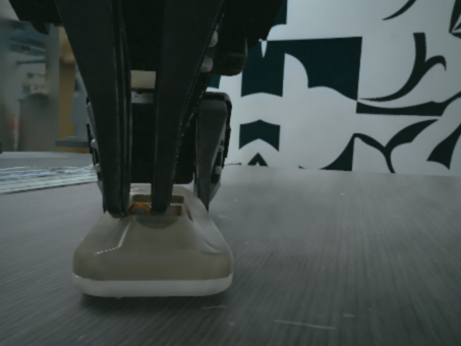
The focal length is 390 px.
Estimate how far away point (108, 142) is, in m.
0.119
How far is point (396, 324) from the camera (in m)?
0.109
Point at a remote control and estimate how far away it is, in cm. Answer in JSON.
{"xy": [160, 252], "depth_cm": 11.2}
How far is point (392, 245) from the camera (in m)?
0.197
